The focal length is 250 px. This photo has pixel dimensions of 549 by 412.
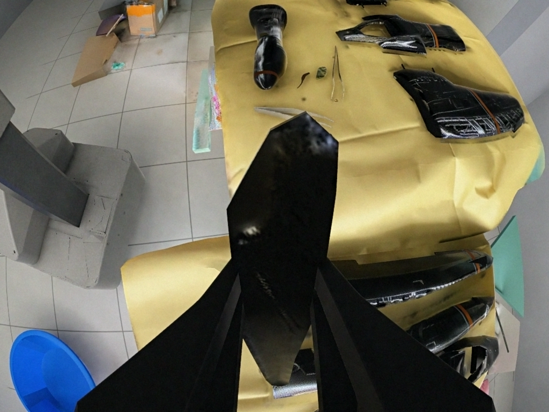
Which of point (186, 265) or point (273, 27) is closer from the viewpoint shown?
point (186, 265)

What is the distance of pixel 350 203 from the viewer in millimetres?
268

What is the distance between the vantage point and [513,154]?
0.254m

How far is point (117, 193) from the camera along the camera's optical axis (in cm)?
72.1

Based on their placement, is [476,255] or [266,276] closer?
[266,276]

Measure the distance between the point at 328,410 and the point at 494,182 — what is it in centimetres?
39.0

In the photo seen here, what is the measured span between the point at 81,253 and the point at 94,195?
204 millimetres

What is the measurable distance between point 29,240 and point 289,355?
90.4 cm

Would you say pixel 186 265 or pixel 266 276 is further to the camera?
pixel 186 265

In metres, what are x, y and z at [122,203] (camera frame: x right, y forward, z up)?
(-0.523, 0.751, 0.010)

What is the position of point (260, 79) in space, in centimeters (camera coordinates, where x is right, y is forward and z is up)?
(-1.7, 27.4, 15.2)

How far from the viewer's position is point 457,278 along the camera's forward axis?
0.241 m

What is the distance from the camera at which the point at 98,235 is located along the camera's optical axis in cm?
66.4

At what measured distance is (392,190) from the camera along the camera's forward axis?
26.6cm

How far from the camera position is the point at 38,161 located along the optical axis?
0.414 meters

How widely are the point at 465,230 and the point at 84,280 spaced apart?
0.944 metres

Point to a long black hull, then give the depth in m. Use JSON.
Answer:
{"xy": [469, 311], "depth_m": 0.244}

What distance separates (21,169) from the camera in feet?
1.175
